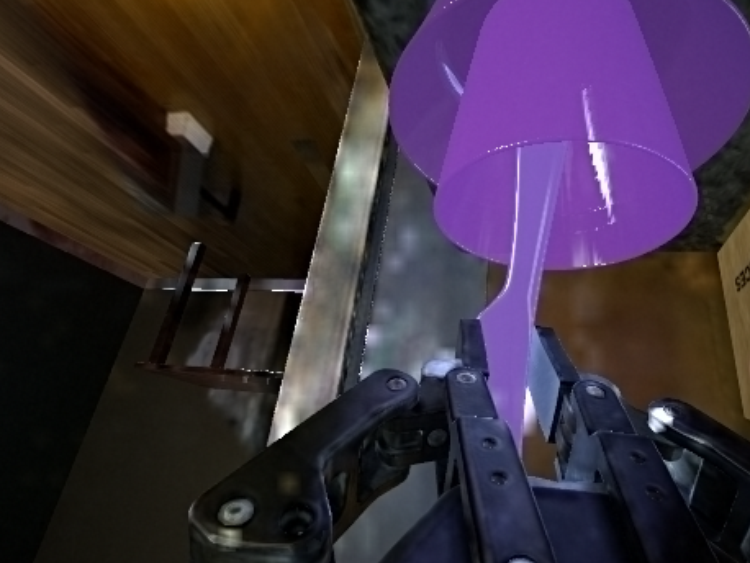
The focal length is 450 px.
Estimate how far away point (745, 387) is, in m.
0.267
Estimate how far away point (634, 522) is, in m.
0.076
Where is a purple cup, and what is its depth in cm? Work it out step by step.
Position in the image: (523, 90)
Edges: (442, 165), (662, 89)
Span in pixels = sqrt((662 - 442)^2 + (165 - 89)^2) = 233 px
Real span: about 6.4 cm
Depth = focal length * real span / span in pixels = 450 * 6.4 / 233 = 12.4 cm
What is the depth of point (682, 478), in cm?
12.0
